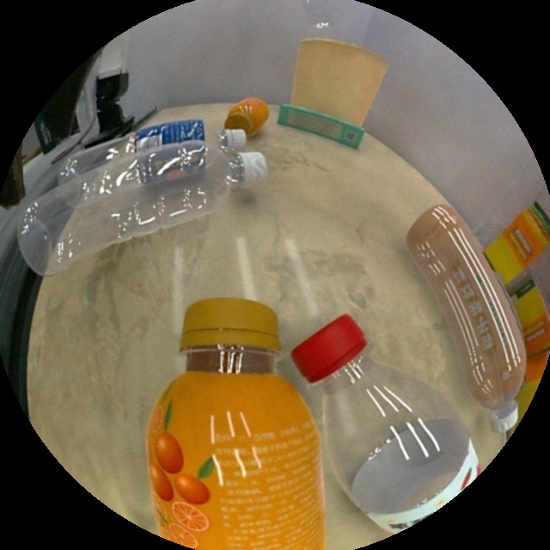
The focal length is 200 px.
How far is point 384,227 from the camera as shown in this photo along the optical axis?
0.620 ft

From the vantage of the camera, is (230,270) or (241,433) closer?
(241,433)

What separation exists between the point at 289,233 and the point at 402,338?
122mm

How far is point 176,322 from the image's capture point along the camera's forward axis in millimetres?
104

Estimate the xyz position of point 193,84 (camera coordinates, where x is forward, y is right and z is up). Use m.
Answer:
(0.414, -0.283, 0.663)

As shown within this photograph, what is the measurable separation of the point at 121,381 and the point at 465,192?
2.026 feet

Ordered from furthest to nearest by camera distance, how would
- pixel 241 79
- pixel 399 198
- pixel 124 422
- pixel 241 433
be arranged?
1. pixel 241 79
2. pixel 399 198
3. pixel 124 422
4. pixel 241 433

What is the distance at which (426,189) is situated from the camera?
12.56 inches

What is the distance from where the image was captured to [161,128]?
0.417 feet

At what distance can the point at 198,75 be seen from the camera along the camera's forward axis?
0.388 metres

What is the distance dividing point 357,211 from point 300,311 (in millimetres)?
138

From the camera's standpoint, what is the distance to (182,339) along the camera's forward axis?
0.199 ft

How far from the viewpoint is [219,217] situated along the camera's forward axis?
155 millimetres

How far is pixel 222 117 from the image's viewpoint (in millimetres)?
353

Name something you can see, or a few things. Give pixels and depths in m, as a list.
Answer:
- orange plastic bottle (221,489): 0.024 m
- clear plastic bottle (206,183): 0.113 m

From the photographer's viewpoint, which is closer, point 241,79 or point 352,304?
point 352,304

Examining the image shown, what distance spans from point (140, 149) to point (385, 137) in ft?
2.203

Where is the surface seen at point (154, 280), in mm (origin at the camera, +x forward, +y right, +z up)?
(115, -81, -4)
